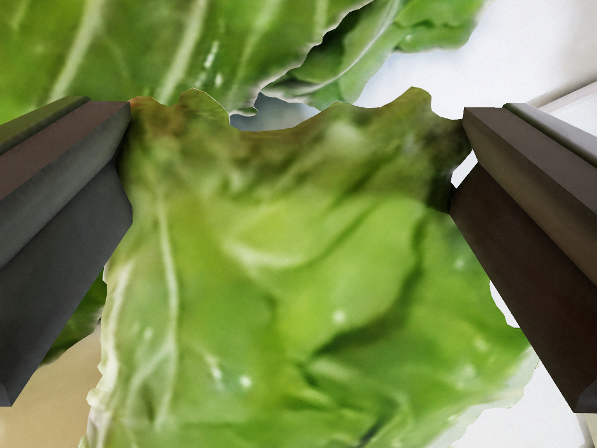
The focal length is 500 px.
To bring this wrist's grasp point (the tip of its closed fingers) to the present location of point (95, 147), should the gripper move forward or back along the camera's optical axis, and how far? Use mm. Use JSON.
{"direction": "back", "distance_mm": 27}

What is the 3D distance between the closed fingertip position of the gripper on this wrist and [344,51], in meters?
0.050

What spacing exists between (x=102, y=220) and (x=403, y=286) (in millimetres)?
59

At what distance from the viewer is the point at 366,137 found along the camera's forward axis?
0.306 feet

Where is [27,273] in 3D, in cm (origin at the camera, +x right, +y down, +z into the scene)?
(-3.5, 0.6, 6.4)

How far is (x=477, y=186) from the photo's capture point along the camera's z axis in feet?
0.311

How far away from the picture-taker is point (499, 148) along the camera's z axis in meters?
0.077

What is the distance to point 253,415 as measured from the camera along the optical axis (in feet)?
0.359

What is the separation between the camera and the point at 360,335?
0.104 meters

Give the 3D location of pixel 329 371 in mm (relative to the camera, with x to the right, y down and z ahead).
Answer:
(7, 31, 106)

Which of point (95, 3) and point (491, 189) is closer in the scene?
point (491, 189)

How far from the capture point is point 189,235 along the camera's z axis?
9.4cm

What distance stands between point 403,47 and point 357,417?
116mm

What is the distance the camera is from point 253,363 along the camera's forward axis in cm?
10.3

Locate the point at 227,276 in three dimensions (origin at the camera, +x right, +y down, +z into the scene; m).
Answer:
(-0.013, 0.010, 0.095)

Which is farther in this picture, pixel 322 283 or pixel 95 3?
pixel 95 3

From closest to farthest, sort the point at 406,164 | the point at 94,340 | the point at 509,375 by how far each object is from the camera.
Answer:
1. the point at 406,164
2. the point at 509,375
3. the point at 94,340

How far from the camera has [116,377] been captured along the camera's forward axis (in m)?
0.109

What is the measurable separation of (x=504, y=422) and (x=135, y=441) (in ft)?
0.568

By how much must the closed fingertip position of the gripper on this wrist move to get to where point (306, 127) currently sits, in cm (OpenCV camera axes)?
(0.2, -0.2, -1.4)

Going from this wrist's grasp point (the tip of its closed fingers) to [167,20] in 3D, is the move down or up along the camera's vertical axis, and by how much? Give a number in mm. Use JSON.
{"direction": "up", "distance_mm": 35}

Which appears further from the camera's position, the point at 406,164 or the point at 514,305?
the point at 406,164

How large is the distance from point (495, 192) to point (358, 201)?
2.4cm

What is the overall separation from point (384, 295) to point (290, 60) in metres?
0.075

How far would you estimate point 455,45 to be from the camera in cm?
16.2

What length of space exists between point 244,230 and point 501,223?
0.045 meters

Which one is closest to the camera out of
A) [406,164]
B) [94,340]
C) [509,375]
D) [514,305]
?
[514,305]
